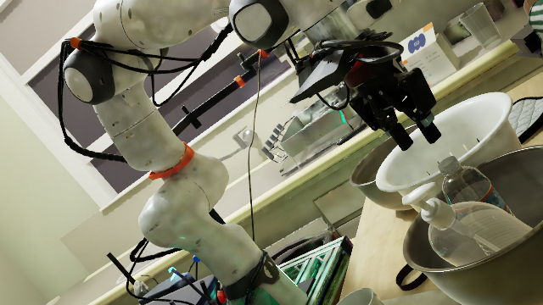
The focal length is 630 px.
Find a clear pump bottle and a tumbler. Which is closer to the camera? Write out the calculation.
Clear pump bottle: pixel (482, 230), depth ≈ 71.2 cm
Tumbler: pixel (475, 24), depth ≈ 192.8 cm
Comparison: 71.2 < 192.8
Answer: clear pump bottle
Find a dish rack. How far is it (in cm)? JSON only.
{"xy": [315, 116], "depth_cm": 254.1}
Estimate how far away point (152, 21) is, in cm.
99.7
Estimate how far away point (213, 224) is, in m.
1.272
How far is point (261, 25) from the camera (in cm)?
85.8
